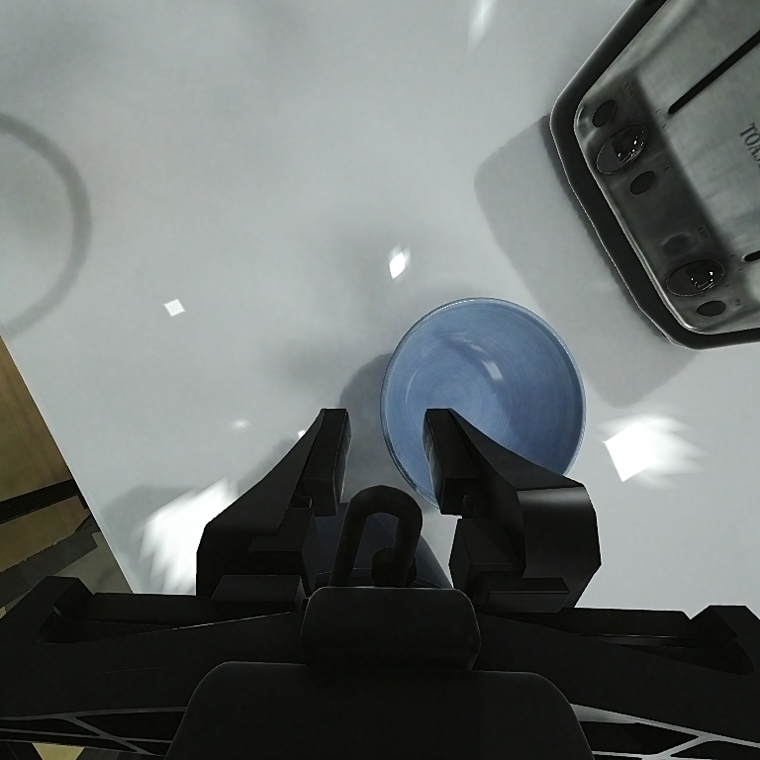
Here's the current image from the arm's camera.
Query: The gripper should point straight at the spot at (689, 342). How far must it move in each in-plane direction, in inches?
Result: Translate 10.6 inches right and 0.5 inches up.
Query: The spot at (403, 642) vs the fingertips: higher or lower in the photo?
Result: The spot at (403, 642) is lower in the photo.
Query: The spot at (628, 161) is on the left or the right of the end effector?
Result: That's right.
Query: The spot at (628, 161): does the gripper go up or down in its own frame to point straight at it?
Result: The gripper should go up.
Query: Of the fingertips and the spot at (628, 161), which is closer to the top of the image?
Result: The spot at (628, 161) is closer to the top edge than the fingertips.
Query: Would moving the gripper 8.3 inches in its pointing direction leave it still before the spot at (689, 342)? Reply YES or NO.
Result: NO
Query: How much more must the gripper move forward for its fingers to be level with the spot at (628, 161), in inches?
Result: Roughly 5.2 inches ahead of the tips.
